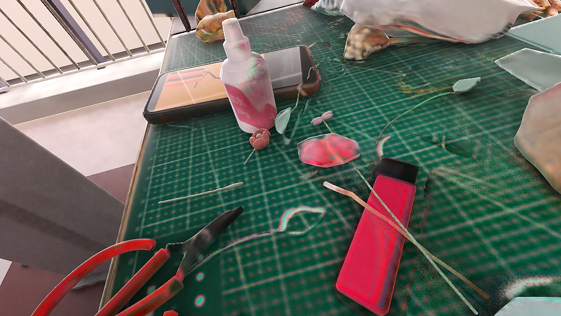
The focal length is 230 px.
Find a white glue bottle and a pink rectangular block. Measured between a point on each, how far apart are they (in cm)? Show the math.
White glue bottle: pixel (249, 113), depth ≈ 16.6 cm
Pink rectangular block: pixel (375, 246), depth ≈ 10.9 cm
Offset across the image ≈ 9.9 cm
Depth offset = 16.6 - 10.9 = 5.7 cm
Total distance = sqrt(offset across the image^2 + depth offset^2) = sqrt(9.9^2 + 5.7^2) = 11.4 cm
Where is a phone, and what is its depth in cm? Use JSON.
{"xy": [182, 85], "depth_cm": 22.5}
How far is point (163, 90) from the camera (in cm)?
22.4
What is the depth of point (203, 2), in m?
0.309
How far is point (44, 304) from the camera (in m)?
0.119
